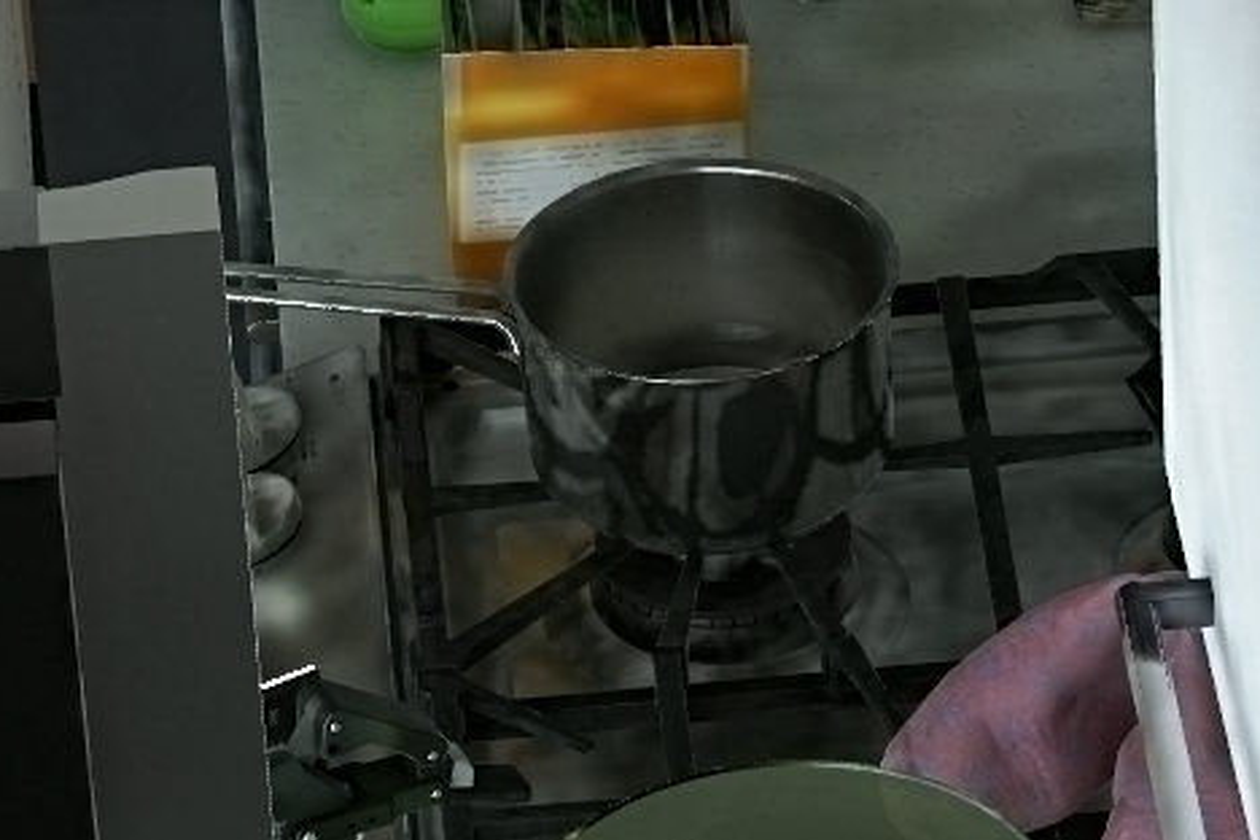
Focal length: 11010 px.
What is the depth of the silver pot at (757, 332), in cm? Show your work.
True size ≈ 15.9 cm
Opposite edges: (546, 205), (625, 543)
Apparent size = √((625 - 546)² + (543 - 205)²) = 347 px
Depth = focal length · true size / apparent size = 11010 · 15.9 / 347 = 504.5 cm
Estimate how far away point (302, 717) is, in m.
4.363
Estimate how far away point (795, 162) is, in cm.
512.6
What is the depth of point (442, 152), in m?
5.149
